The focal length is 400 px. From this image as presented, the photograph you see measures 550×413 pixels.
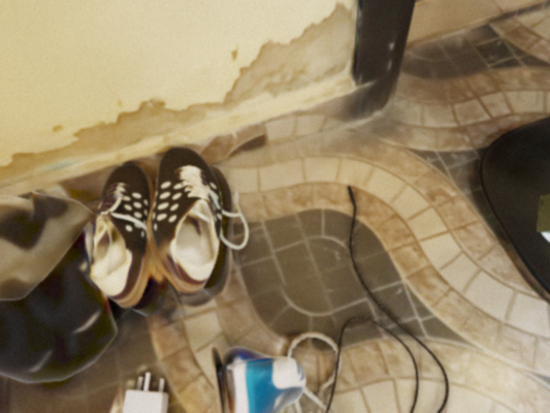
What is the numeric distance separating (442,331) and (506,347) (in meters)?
0.086

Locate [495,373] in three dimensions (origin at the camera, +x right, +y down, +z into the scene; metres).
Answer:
(0.307, 0.232, 0.570)

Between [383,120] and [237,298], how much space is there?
43.2cm

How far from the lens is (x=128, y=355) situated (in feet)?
2.091

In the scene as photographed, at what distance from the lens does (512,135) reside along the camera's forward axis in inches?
27.49

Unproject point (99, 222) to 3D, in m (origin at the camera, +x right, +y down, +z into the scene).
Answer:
(-0.259, 0.024, 0.591)

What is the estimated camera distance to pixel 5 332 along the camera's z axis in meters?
0.539

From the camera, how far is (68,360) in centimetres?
57.9

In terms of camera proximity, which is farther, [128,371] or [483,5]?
[483,5]

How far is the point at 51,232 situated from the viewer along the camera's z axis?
0.533 m

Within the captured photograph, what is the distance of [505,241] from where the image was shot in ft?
2.135

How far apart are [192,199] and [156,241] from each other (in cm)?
8.4

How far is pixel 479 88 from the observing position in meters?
0.788

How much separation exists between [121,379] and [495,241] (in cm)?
62.8

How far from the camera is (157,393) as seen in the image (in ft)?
1.906

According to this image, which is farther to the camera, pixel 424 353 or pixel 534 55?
pixel 534 55

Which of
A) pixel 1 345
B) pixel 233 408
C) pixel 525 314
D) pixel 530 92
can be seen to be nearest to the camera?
pixel 233 408
